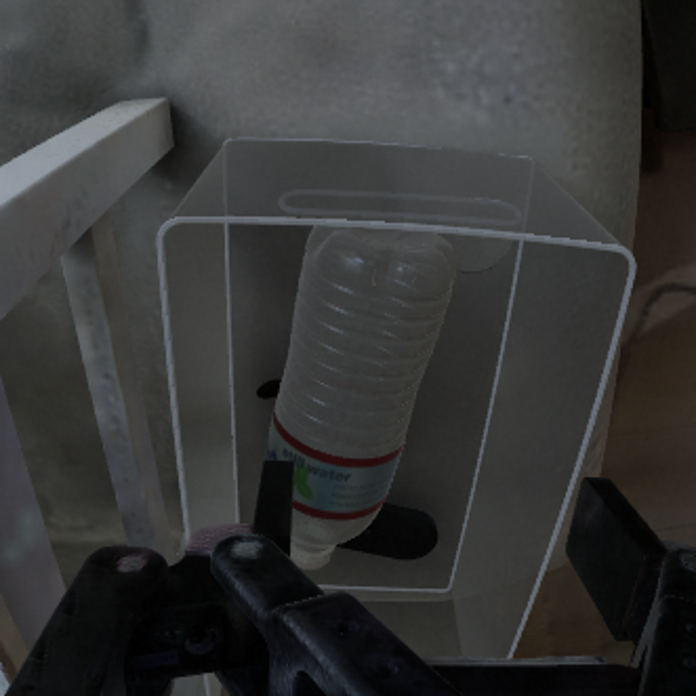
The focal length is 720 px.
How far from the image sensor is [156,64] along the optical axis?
13.17 inches

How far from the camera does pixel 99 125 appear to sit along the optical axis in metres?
0.274

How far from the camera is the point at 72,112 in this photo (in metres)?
0.343

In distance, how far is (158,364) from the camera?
1.347ft

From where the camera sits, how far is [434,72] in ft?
0.997

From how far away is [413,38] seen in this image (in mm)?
295

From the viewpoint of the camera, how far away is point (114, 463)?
0.287 m

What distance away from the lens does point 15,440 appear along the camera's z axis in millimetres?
167

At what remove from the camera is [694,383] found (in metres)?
0.915
